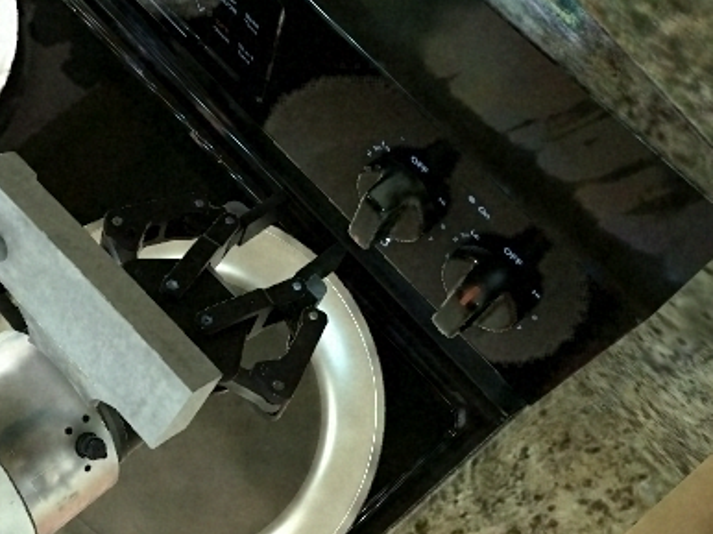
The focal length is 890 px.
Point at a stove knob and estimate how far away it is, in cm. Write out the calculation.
Pixel: (394, 200)
Opposite edges: (360, 203), (431, 203)
Size in the image = 431 - 360 = 71 px
Actual size: about 4.0 cm
Depth = focal length * actual size / size in the image = 890 * 4.0 / 71 = 50.1 cm
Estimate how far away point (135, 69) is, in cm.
81.2
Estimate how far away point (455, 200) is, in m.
0.496
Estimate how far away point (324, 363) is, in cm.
70.7
